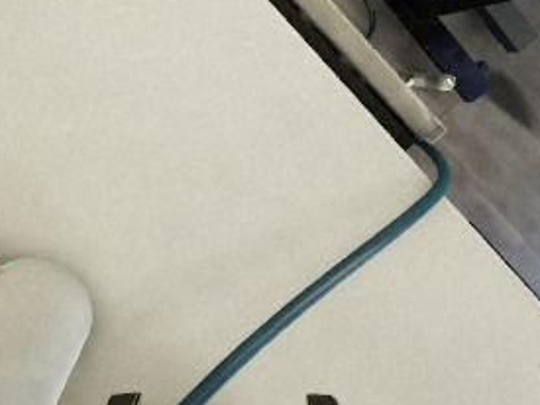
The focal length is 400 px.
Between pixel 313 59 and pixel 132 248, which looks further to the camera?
pixel 132 248

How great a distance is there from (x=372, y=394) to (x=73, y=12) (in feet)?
1.050

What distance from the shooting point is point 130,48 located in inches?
8.80

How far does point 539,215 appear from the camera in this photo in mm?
1279

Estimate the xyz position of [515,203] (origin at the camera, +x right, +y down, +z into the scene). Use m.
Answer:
(0.712, -0.029, 1.260)

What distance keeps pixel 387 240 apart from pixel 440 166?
82 mm

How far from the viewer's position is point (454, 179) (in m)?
1.217

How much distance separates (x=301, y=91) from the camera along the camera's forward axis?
0.243 meters

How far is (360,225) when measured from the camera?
27.8 centimetres

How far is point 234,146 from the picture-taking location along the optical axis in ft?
0.826

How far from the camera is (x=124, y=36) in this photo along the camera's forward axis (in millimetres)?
220

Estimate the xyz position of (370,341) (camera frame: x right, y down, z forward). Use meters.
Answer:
(0.065, 0.083, 0.308)

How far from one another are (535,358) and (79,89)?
1.161 feet

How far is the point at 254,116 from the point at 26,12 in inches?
6.10

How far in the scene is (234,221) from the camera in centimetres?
26.9

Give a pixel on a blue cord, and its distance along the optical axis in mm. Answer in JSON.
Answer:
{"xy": [242, 358], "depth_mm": 217}
